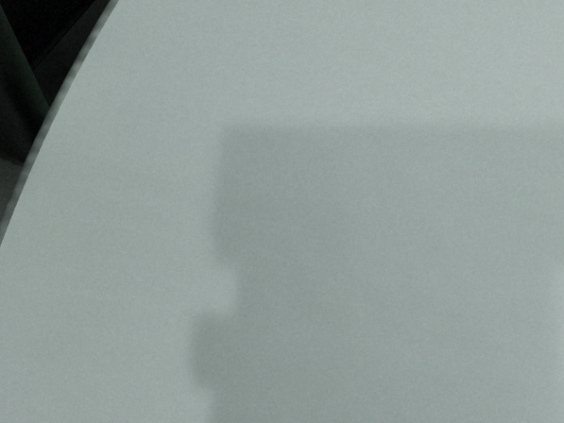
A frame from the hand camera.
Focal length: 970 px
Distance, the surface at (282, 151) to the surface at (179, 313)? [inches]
2.2
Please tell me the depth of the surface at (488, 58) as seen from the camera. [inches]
11.1
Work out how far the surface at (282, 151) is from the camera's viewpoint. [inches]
10.7
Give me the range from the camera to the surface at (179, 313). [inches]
9.9
